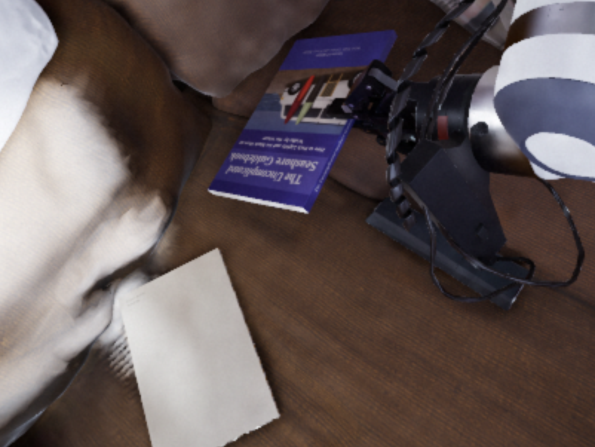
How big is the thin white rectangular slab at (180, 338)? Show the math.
Physical span ≈ 18.5 cm
Edge pixels: (158, 277), (219, 446)
Span in pixels = √((219 - 158)² + (446 - 277)²) = 180 px
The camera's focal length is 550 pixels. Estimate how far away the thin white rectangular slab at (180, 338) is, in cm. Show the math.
Distance from the camera = focal length × physical span / span in pixels = 550 × 18.5 / 180 = 56.5 cm
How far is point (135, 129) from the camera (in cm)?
56.4
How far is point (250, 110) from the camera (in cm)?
73.0
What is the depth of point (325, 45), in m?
0.66
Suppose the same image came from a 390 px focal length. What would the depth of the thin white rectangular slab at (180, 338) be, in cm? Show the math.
Distance from the camera = focal length × physical span / span in pixels = 390 × 18.5 / 180 = 40.1 cm
